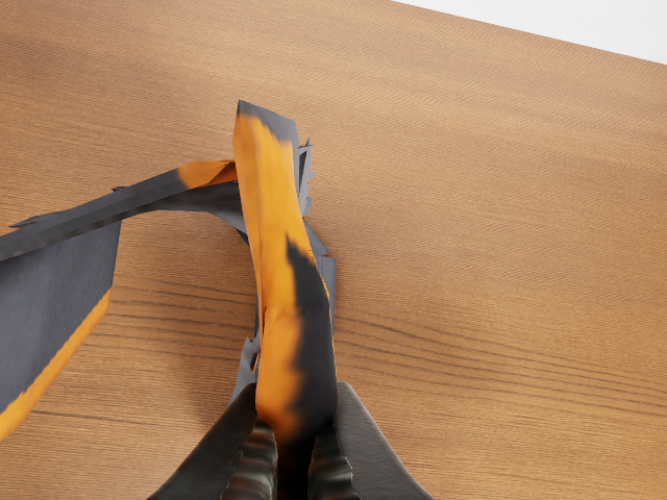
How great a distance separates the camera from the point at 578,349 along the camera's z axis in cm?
53.1

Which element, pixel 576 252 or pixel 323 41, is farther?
pixel 323 41

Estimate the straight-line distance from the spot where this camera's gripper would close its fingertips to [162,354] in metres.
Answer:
0.397

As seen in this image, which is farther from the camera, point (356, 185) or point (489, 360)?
point (356, 185)

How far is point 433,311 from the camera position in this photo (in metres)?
0.519

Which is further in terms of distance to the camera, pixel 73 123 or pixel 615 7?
pixel 615 7

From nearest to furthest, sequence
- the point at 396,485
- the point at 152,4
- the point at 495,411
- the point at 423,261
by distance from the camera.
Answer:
the point at 396,485 < the point at 495,411 < the point at 423,261 < the point at 152,4

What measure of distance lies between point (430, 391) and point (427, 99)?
0.312m

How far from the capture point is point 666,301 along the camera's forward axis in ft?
1.859

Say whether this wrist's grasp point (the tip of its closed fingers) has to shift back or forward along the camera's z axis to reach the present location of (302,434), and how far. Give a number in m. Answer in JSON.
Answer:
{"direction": "back", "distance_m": 0.021}

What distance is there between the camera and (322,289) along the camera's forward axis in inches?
3.50

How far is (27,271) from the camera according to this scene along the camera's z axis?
0.171m

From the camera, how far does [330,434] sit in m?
0.074

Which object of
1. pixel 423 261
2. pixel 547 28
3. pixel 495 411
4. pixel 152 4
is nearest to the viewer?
pixel 495 411

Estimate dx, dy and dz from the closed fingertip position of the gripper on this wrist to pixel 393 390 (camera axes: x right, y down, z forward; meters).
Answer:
(0.060, 0.096, 0.390)

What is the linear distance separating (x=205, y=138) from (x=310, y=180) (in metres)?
0.109

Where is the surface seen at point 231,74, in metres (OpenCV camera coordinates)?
(-0.104, -0.180, 0.570)

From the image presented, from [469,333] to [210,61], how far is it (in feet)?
1.238

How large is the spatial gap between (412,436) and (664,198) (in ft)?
1.316

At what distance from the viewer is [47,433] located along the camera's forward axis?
43.2 cm

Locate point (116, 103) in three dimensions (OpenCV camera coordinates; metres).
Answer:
(-0.208, -0.141, 0.537)

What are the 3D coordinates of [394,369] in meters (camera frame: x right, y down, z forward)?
(0.055, 0.107, 0.494)

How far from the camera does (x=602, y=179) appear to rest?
0.606 metres

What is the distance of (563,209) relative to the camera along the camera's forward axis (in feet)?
1.914

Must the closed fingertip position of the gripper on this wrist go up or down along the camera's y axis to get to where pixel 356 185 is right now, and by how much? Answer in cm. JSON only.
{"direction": "up", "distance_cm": 9.3}

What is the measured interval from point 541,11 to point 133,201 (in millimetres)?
655

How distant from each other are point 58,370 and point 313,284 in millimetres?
175
